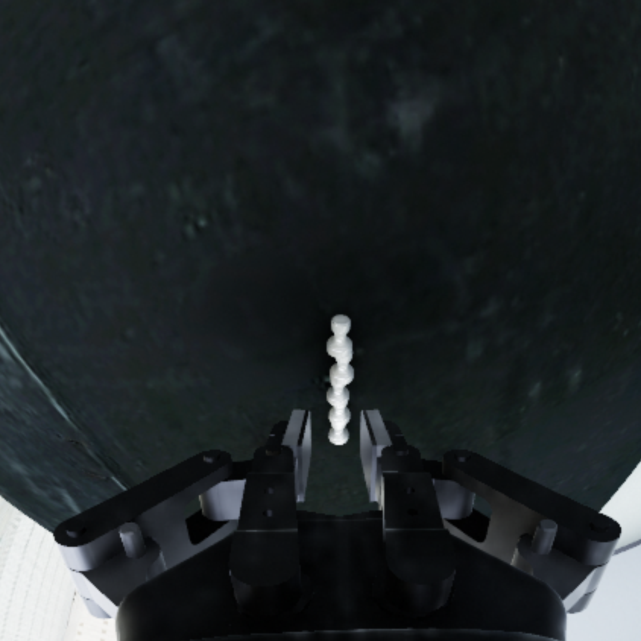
Camera-to-pixel [303, 0] range (centimetres)? Number only. 8.2
What depth would a depth sensor at the camera report for the white lumpy rod @ [336, 433] (centimetres)? Number only. 19.1
Is pixel [258, 222] nearer to the camera than pixel [148, 436], or the other way round? pixel [258, 222]
Determine whether pixel [360, 221] is located at a distance greater than 22 cm from the camera. Nope
Between the white lumpy rod @ [336, 433] and pixel [8, 252], how far is it (centimetres)? Number only. 18.4
Give me the depth of pixel [8, 252]. I need it in centimetres. Number only. 13.2
Can you tell how far pixel [12, 271] is from the camera (centimetres)? Number only. 13.8
What distance separates pixel [5, 217] from the camera (centimetres)? Number only. 12.2
